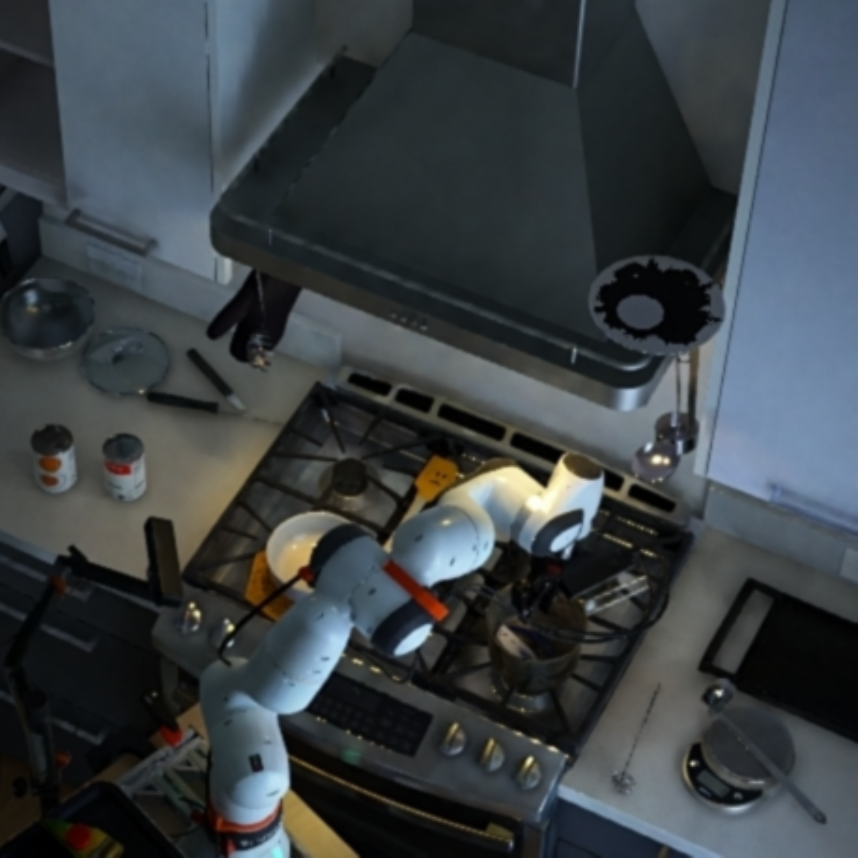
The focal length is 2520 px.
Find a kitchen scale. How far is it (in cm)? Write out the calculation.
Location: (707, 761)
Opposite edges: (691, 742), (755, 809)
Apparent size = sqrt((755 - 691)**2 + (809 - 742)**2) = 93 px
Actual size ~ 15.3 cm
Distance from the camera = focal length * actual size / apparent size = 2520 * 15.3 / 93 = 414.6 cm
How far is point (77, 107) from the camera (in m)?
4.252
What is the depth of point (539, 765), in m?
4.233
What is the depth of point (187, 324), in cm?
498.3
